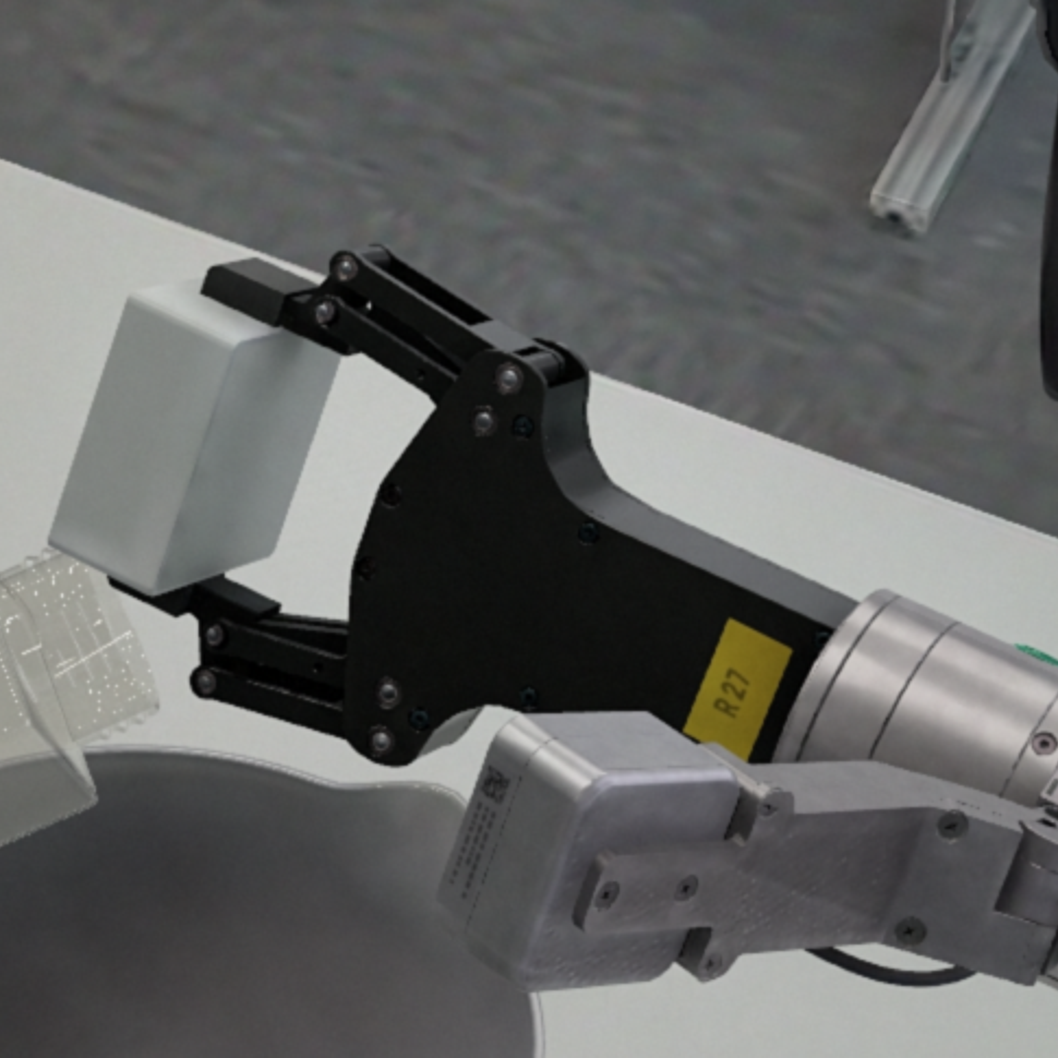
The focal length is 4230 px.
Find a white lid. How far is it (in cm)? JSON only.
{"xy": [243, 435], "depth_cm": 86.2}
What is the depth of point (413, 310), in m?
0.845
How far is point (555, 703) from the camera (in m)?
0.839
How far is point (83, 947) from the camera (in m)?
1.179
